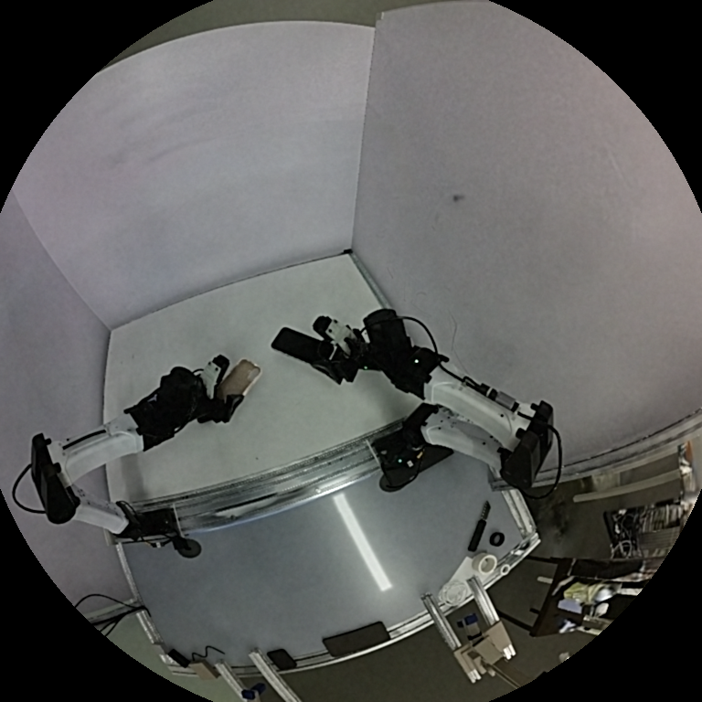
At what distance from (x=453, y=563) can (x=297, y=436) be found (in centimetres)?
56.8

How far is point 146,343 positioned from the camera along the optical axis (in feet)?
2.50

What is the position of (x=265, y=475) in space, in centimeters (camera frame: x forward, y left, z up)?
(61.4, 22.8, -33.4)

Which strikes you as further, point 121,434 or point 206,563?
point 206,563

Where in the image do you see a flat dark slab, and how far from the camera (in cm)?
[355, 643], 35.7 cm

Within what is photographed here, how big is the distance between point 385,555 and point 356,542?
0.09 m

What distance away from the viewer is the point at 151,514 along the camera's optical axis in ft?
1.50

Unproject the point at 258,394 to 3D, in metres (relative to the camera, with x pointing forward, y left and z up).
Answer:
(0.716, 0.270, -0.126)

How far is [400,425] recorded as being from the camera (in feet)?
2.33

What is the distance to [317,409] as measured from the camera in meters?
0.71

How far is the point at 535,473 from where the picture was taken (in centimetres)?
29.6

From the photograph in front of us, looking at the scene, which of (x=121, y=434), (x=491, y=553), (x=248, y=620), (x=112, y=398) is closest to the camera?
(x=121, y=434)

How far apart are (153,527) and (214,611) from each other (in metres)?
0.28

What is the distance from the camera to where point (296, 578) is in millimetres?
463

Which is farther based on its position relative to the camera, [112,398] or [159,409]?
[112,398]

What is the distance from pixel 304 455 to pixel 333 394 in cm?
19.3

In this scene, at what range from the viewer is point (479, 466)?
0.64 meters

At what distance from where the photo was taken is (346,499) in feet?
1.92
